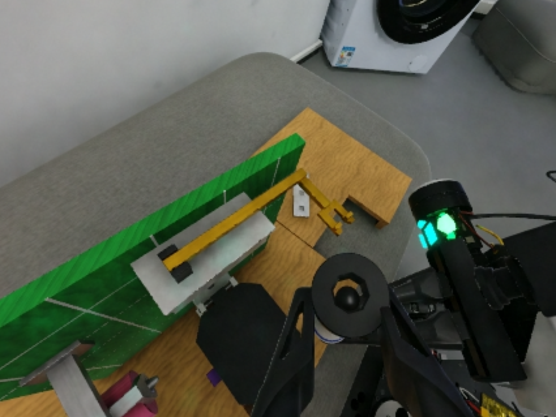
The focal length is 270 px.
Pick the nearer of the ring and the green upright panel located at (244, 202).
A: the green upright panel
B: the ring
B: the ring
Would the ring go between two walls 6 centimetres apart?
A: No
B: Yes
B: Yes
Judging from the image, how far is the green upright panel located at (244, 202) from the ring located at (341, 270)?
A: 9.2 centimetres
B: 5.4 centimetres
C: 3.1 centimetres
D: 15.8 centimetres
A: 9.2 centimetres
